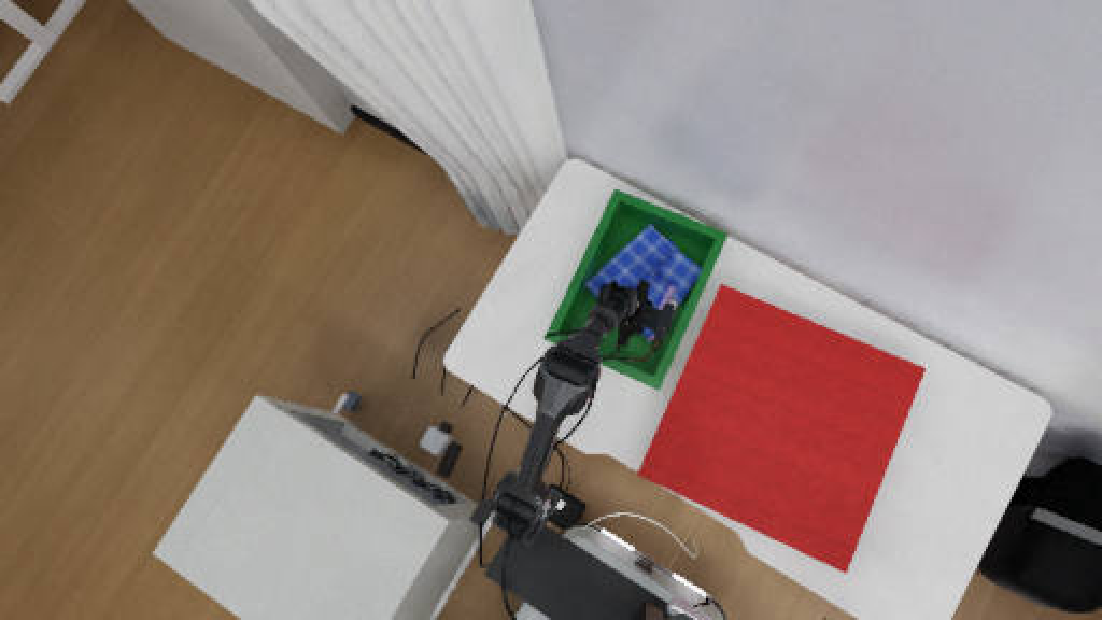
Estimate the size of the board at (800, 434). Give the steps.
Physical size ≈ 45.2 cm
Edges: (678, 381), (886, 471)
Size in pixels = √((886 - 678)² + (471 - 381)²) = 227 px
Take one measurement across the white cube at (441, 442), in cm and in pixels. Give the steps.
Physical size ≈ 14.7 cm
Edges: (431, 426), (454, 464)
Size in pixels = √((454 - 431)² + (464 - 426)²) = 44 px
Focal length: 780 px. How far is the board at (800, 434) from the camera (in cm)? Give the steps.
Depth = focal length × physical size / size in pixels = 780 × 45.2 / 227 = 155.3 cm
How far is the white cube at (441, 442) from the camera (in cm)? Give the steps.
Depth = focal length × physical size / size in pixels = 780 × 14.7 / 44 = 260.6 cm
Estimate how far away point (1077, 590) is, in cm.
193.2
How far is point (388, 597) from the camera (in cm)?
181.9
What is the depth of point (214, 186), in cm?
281.5
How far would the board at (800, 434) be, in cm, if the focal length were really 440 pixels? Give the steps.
Depth = focal length × physical size / size in pixels = 440 × 45.2 / 227 = 87.6 cm
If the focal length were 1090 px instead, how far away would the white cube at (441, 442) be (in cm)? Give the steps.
Depth = focal length × physical size / size in pixels = 1090 × 14.7 / 44 = 364.2 cm
